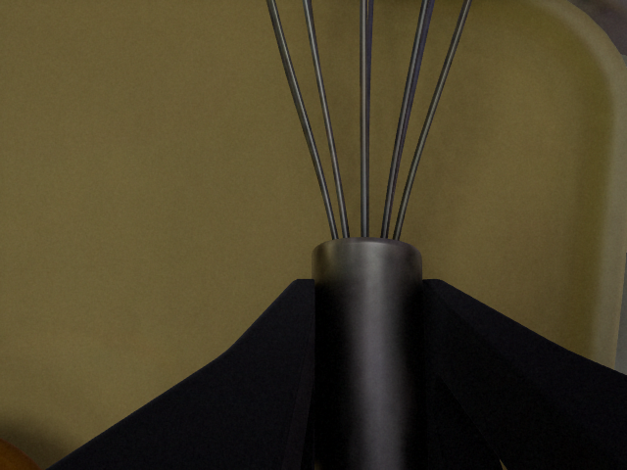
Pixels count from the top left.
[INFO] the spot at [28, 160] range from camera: 15.0 cm
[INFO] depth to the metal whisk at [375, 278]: 8.3 cm
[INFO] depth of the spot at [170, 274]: 14.4 cm
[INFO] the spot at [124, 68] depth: 15.7 cm
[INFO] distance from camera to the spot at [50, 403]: 13.7 cm
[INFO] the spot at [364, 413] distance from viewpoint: 8.0 cm
